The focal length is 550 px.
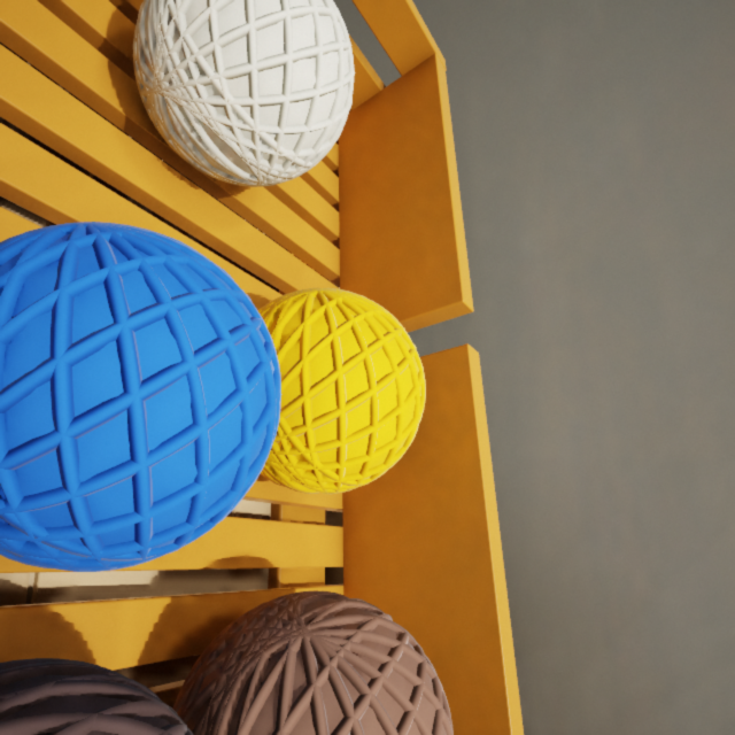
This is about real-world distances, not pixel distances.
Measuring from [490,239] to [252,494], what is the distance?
0.864 feet

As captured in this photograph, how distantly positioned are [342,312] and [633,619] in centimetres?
22.8

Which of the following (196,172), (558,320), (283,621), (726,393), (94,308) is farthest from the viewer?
(558,320)

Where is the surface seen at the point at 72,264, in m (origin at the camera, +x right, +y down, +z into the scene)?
(-0.064, -0.022, 0.118)

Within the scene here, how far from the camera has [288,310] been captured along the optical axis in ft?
0.700

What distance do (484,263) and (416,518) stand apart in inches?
8.18

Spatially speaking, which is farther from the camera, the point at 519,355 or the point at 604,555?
the point at 519,355

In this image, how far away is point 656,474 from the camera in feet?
0.998

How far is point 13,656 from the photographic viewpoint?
0.155 m

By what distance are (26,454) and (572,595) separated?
0.293m

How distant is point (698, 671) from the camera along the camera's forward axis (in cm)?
26.9

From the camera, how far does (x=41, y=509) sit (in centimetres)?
11.3

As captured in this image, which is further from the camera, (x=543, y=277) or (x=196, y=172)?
(x=543, y=277)

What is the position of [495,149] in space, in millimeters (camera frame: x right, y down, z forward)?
(101, -171, 431)

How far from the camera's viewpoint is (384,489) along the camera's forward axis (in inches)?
11.65

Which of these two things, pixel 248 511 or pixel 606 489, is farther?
pixel 606 489

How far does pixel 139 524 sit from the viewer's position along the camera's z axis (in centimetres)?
12.1

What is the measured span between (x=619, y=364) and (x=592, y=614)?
14.4 centimetres

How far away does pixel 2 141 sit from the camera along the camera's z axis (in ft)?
0.607

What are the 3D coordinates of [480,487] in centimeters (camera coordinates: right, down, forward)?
(5.4, 5.7, 26.1)

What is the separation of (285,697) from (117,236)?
0.130 meters

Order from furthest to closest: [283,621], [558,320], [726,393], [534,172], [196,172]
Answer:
[534,172] → [558,320] → [726,393] → [196,172] → [283,621]

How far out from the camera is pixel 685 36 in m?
0.376
